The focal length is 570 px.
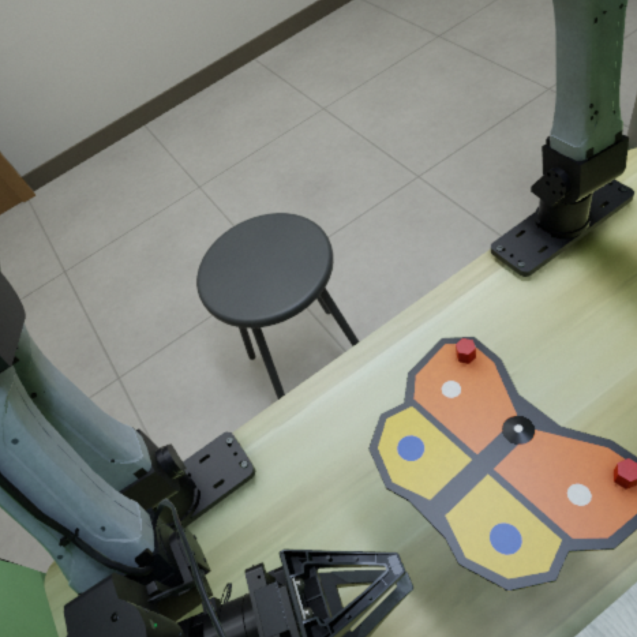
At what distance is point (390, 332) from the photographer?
0.76 m

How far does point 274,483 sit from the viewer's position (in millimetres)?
679

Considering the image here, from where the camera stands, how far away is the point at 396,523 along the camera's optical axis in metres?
0.62

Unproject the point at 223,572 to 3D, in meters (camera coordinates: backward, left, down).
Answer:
(-0.633, 0.107, 0.284)

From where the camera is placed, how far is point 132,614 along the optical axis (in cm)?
34.4

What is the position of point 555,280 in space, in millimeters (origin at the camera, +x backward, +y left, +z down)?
(-749, -309, -50)

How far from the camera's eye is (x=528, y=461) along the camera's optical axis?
434mm

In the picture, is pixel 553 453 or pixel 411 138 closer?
pixel 553 453

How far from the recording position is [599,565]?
1.817ft

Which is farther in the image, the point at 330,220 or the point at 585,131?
the point at 330,220

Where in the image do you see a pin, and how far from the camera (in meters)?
[628, 475], 0.397 meters

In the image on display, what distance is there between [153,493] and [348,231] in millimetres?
1458

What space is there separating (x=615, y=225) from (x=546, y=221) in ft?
0.33

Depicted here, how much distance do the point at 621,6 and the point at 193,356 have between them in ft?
4.78

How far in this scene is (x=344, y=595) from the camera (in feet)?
1.94

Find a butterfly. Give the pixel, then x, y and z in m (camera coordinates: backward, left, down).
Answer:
(458,469), at (-0.443, -0.109, 0.118)

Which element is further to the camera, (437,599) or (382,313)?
(382,313)

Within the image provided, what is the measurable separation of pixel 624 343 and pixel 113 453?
577mm

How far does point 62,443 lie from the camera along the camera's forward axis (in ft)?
1.33
